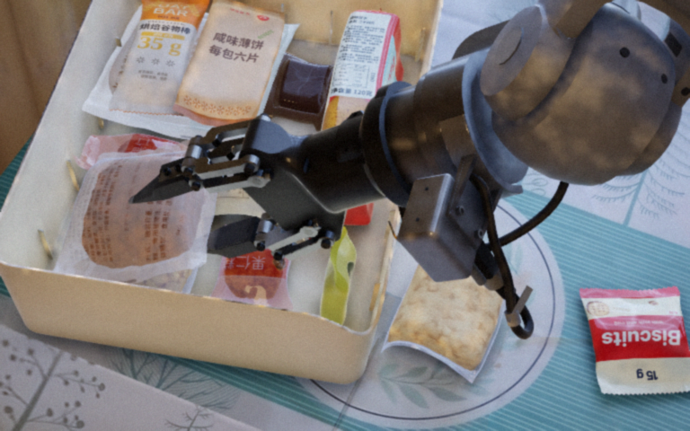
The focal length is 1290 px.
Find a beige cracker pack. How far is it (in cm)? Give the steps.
Position in the image: (218, 61)
Edges: (194, 51), (269, 77)
Size in pixels = sqrt((269 - 194)^2 + (77 - 51)^2) = 79 px
True size ≈ 6.0 cm
Distance = focal length * true size / size in pixels = 1290 * 6.0 / 79 = 98.0 cm
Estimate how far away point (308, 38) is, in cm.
102.6
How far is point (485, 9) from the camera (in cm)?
105.5
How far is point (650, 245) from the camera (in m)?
0.914
